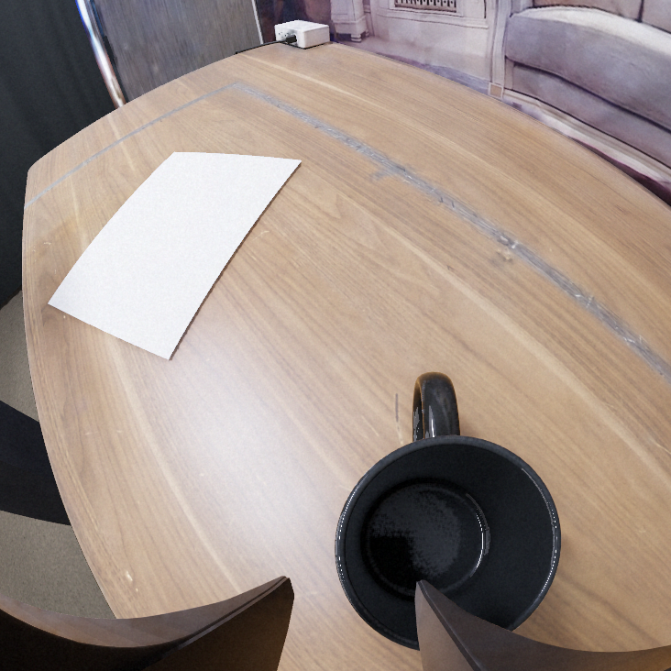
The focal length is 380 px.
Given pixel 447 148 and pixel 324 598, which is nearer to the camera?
pixel 324 598

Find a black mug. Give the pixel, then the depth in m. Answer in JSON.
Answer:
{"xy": [399, 514], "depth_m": 0.218}

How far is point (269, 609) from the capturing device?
7.9cm

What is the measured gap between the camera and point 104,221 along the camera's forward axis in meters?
0.42

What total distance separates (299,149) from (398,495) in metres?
0.41

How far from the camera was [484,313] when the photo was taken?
0.29m

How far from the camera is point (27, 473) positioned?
469 mm

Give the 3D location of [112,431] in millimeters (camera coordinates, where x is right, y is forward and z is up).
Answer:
(-190, 274, -80)

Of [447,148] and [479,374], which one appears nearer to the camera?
[479,374]

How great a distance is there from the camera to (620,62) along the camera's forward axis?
269 millimetres

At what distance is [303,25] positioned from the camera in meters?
0.67

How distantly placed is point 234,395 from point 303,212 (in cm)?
20.1

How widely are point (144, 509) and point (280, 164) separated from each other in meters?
0.39

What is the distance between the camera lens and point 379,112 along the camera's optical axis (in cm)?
47.6

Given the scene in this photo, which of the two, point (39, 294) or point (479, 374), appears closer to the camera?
point (479, 374)

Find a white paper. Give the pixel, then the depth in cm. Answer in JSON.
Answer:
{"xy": [162, 287], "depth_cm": 34.1}

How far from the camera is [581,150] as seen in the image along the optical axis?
40.6 centimetres

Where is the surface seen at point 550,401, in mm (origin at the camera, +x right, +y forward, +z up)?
(160, 247, -51)

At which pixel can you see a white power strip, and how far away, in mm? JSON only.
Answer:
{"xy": [303, 34], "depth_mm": 640}

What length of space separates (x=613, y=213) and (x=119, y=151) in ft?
2.44
